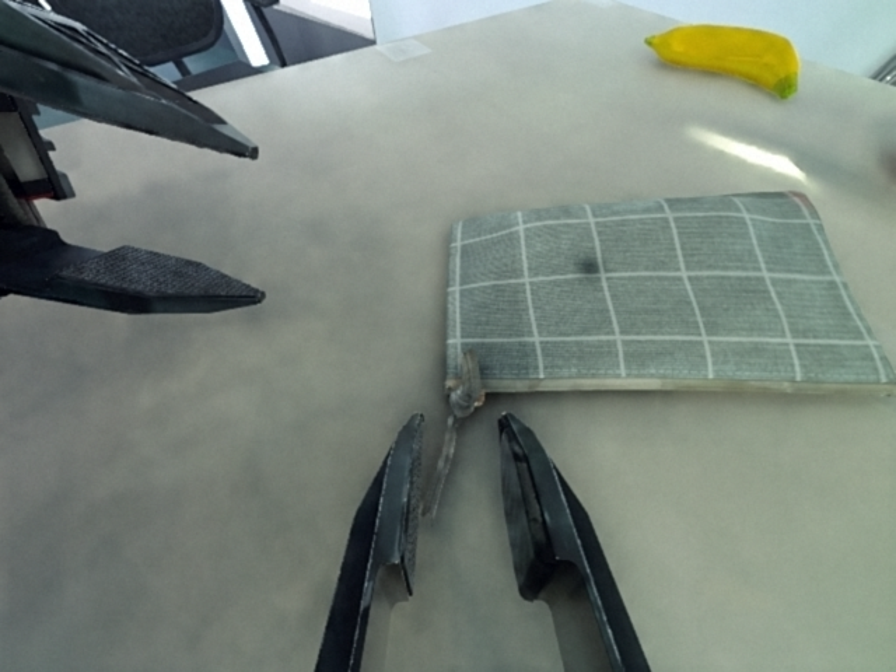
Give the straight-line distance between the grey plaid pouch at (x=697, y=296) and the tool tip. 14 cm
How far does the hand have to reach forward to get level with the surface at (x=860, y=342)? 3 cm
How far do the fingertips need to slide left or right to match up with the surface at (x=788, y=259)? right 18 cm
